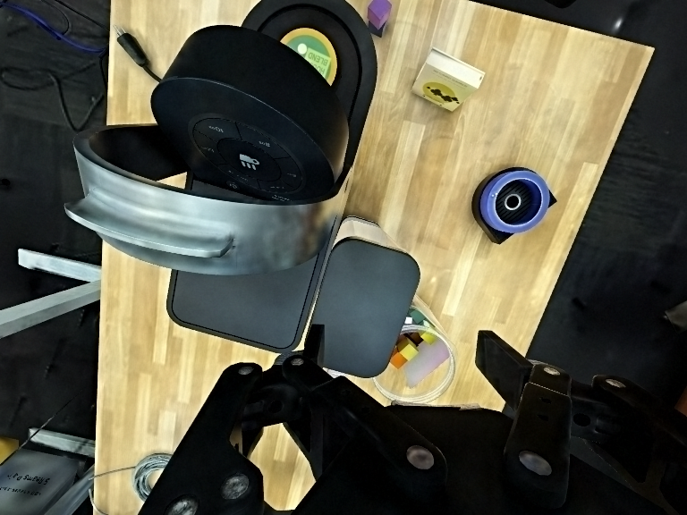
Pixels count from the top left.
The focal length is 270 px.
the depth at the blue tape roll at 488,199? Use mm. Around 445 mm.
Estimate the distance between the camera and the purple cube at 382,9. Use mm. Around 396 mm.
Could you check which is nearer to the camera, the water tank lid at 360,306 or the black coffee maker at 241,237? The black coffee maker.
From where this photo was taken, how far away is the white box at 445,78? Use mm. Around 384 mm.
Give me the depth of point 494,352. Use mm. Around 131 mm.
